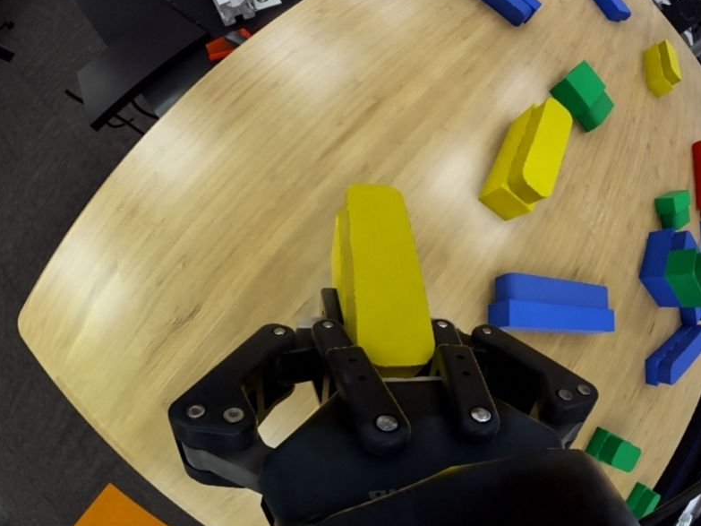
Tell me: the long blue block at x=580, y=306 or the yellow block at x=523, y=176, which is nearer the camera? -> yellow block
What's the distance to the green block at x=687, y=282 from the camera position? Measure in millimetres. -> 220
Estimate the camera's range to the point at x=277, y=448. Measure in millimetres. -> 70
How far away does the point at x=189, y=292 sit from the point where this was shot? Measure in millimetres. -> 223
depth check: the point at x=411, y=159 vs the point at x=195, y=50, which is farther -> point at x=195, y=50
